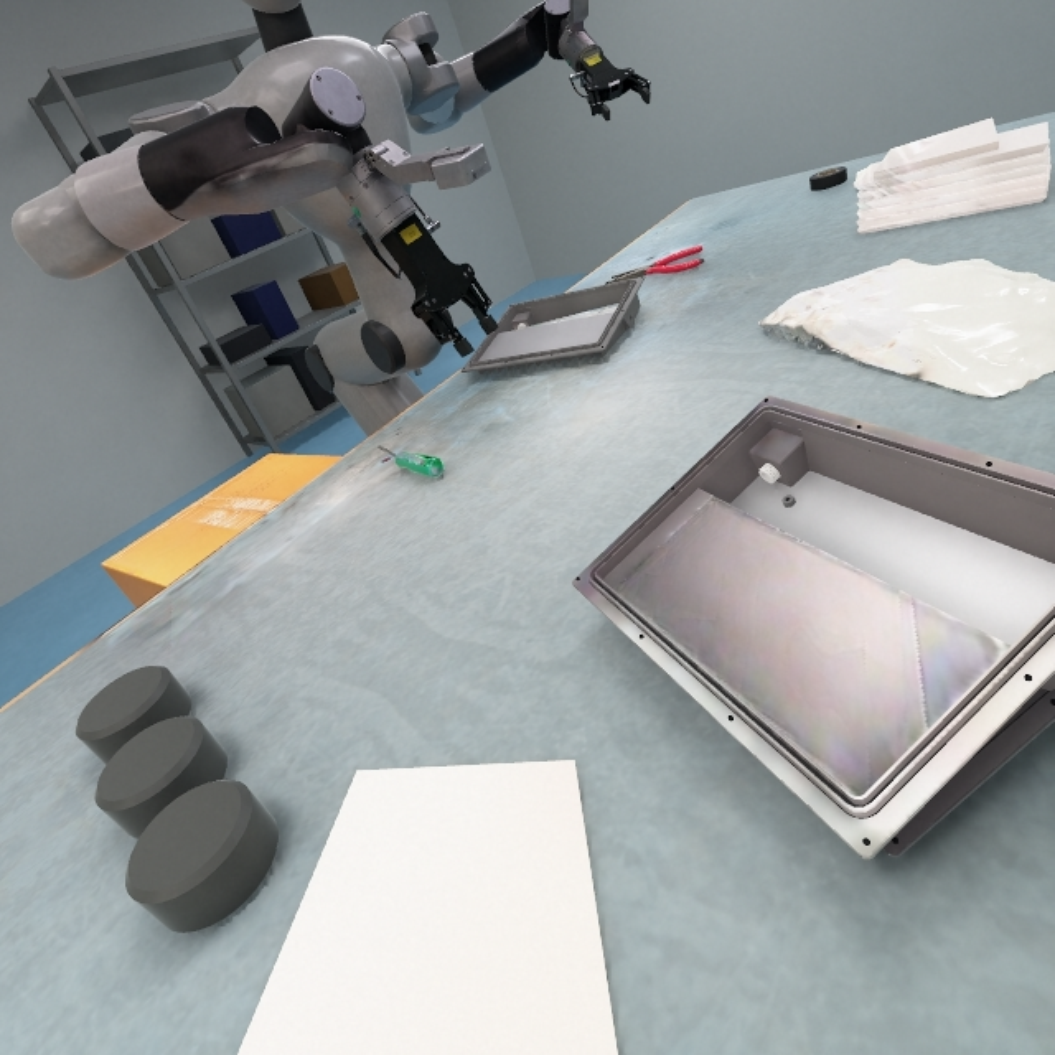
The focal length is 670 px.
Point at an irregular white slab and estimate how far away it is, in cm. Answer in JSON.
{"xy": [920, 330], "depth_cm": 56.3}
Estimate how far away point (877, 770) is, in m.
0.248
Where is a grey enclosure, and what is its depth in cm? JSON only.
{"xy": [882, 630], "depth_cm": 28.2}
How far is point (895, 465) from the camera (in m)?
0.338
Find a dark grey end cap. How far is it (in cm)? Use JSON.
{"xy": [206, 859], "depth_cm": 32.4}
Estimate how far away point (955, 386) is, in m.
0.508
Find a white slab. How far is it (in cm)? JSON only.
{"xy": [1021, 172], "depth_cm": 78.5}
